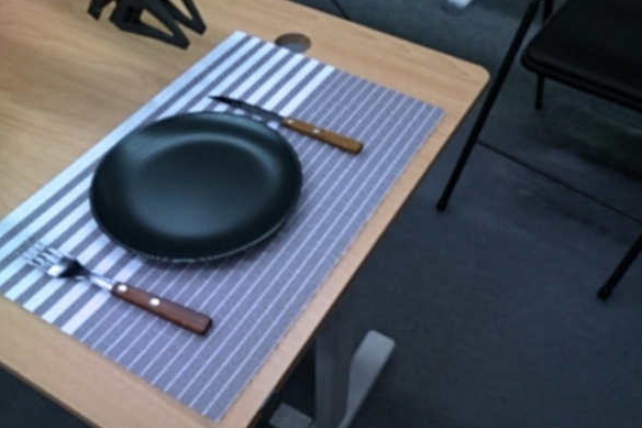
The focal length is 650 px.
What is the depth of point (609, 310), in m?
1.357
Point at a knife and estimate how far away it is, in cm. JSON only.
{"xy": [328, 135], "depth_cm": 71.8}
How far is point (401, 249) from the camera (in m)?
1.449
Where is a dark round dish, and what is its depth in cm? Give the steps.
Position in the image: (202, 214)
Edge pixels: (89, 187), (302, 187)
Size in the image = 302 - 89 = 213 px
Real size ≈ 21.1 cm
Depth = focal length · real size / size in the image = 650 · 21.1 / 213 = 64.4 cm
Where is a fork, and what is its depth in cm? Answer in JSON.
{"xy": [184, 321], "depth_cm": 55.5}
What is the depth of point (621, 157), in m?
1.669
